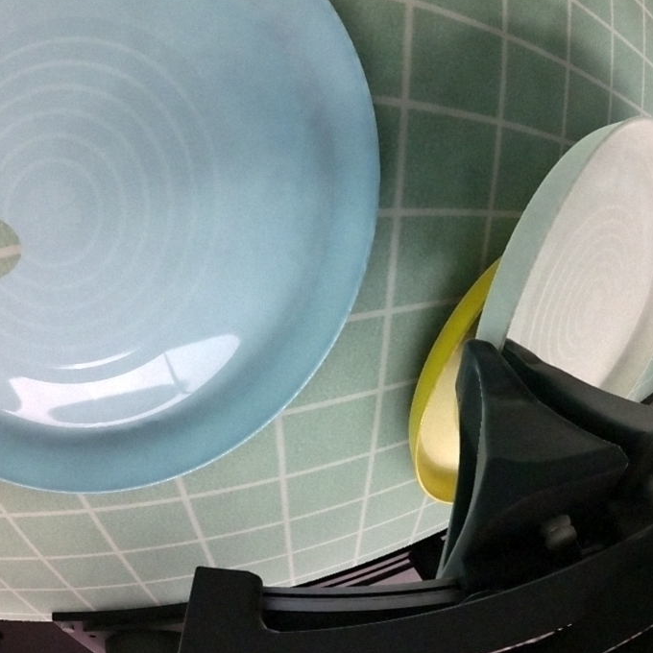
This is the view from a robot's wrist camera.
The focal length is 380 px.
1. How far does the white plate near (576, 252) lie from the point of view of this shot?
5.1 inches.
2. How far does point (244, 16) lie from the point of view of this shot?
3.2 inches.
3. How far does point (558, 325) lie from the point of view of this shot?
5.8 inches.
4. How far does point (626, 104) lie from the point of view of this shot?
6.0 inches.
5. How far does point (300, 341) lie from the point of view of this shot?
4.9 inches.
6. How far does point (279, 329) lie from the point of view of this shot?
5.0 inches.
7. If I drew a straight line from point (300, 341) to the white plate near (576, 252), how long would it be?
4.5 inches.
